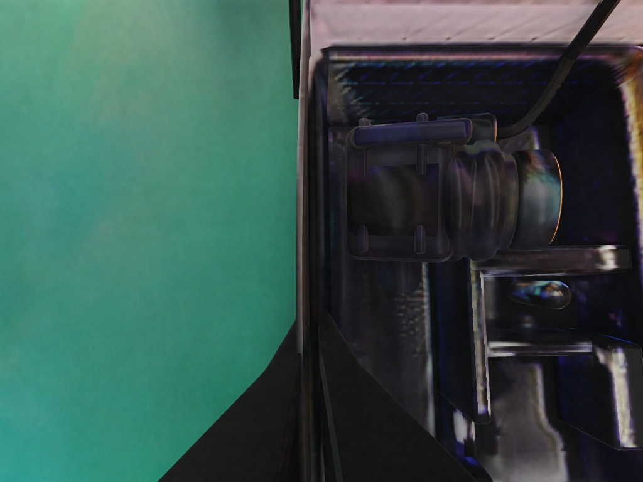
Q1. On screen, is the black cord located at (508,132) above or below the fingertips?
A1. The black cord located at (508,132) appears above the fingertips in the image.

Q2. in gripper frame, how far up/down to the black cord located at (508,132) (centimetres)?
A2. In the end effector's frame, the vertical correction needed to align with the black cord located at (508,132) is 6 centimetres up.

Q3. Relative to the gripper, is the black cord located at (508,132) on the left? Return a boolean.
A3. False

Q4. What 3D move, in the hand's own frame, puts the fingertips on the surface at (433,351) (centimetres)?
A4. Right by 5 centimetres / down by 2 centimetres / forward by 1 centimetre.

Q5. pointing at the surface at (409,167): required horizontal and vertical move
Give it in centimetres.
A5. Right by 3 centimetres / up by 5 centimetres.

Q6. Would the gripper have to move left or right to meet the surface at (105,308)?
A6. Left.

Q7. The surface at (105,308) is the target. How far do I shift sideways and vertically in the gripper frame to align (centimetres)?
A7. To center the surface at (105,308) on the tool axis, the gripper moves 10 centimetres left and 3 centimetres down.

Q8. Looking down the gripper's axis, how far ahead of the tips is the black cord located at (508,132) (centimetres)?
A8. 3 centimetres.

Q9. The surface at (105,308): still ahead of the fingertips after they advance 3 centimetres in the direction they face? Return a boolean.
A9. True

